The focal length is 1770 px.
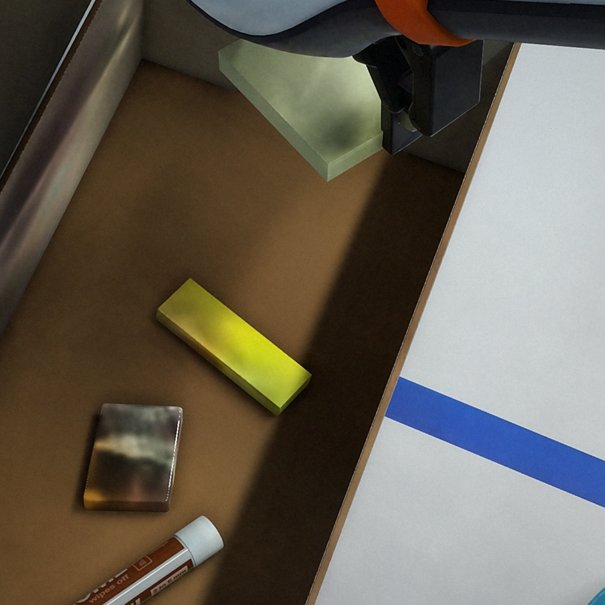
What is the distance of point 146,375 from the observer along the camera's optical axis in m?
0.873

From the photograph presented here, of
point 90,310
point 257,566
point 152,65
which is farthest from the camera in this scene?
point 152,65

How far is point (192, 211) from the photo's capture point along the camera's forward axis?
919mm

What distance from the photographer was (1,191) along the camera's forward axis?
30.59 inches

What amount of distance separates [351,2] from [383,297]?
0.472 m

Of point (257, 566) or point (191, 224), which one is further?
point (191, 224)

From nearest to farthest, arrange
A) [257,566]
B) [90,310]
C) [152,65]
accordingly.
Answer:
[257,566]
[90,310]
[152,65]

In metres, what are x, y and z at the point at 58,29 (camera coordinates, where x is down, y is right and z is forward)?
(-0.124, -0.111, 0.805)

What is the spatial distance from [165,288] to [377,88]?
220 millimetres

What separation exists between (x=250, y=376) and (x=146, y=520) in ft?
0.284

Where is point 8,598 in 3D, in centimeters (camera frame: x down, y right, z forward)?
(13.6, -13.5, 81.3)

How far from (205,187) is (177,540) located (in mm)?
203

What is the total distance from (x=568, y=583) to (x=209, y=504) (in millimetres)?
175

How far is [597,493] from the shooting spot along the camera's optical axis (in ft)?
2.851

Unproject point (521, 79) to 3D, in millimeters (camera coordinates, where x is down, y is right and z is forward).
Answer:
(-124, 122, 984)

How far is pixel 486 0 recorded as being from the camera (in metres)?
0.403

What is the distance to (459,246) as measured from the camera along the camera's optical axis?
92.9cm

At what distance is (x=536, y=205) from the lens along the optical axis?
94.5 centimetres

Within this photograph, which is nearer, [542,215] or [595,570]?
[595,570]

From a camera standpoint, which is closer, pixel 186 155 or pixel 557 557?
pixel 557 557

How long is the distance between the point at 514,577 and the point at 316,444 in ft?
0.375

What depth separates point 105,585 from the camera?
80.5 centimetres

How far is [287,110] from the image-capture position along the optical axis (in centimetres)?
75.2
